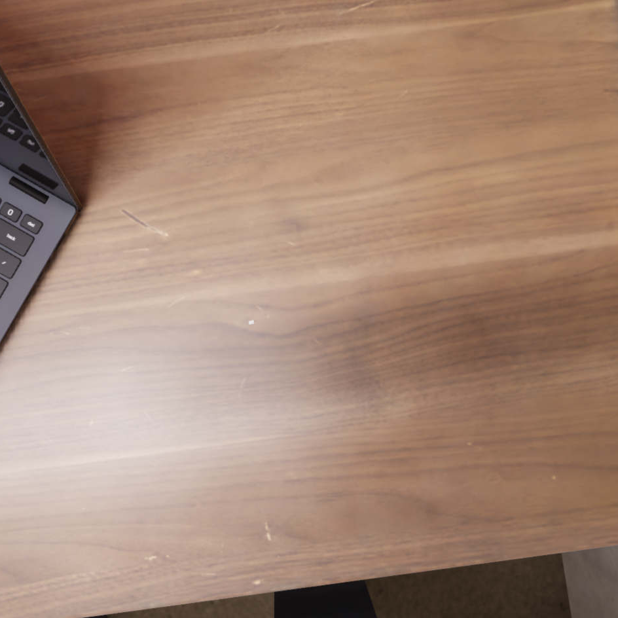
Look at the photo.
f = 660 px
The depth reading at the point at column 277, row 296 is 0.474 metres.
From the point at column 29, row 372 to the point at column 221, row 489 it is 0.162 metres.
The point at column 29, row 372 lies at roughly 0.465 metres from the camera.
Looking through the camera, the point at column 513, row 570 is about 1.360 metres away.
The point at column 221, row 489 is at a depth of 0.470 metres.
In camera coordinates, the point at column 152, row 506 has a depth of 0.468 metres.
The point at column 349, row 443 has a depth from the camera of 0.475 metres.
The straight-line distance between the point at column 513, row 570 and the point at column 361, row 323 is 1.091 metres.
